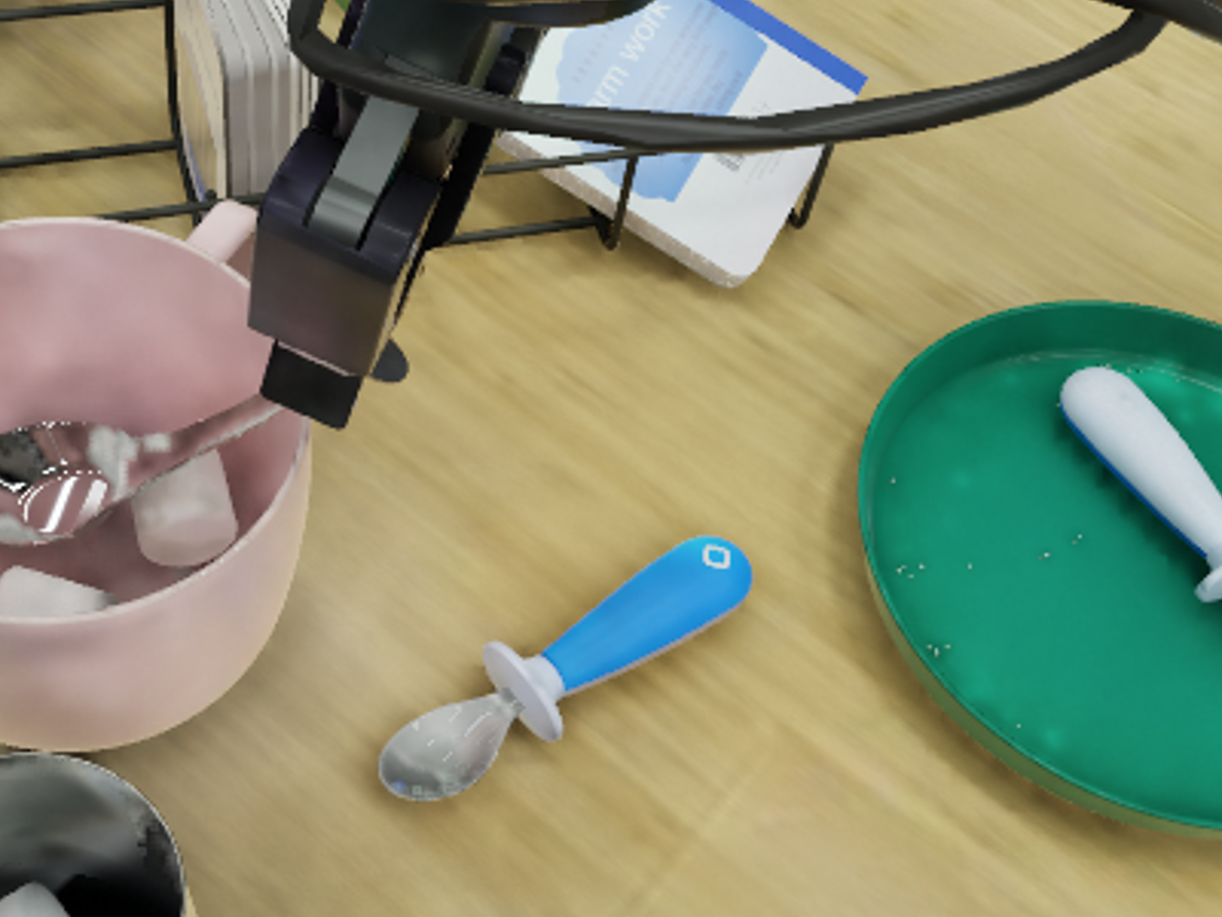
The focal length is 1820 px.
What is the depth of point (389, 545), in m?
0.54
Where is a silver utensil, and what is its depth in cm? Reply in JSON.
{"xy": [29, 505], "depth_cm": 52.1}
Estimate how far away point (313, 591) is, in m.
0.52
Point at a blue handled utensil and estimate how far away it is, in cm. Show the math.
Location: (655, 615)
Opposite edges: (379, 768), (750, 569)
Apparent size = √((750 − 379)² + (768 − 569)²) = 421 px
True size ≈ 12.1 cm
Depth = focal length × true size / apparent size = 1820 × 12.1 / 421 = 52.3 cm
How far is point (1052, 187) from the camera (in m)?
0.65
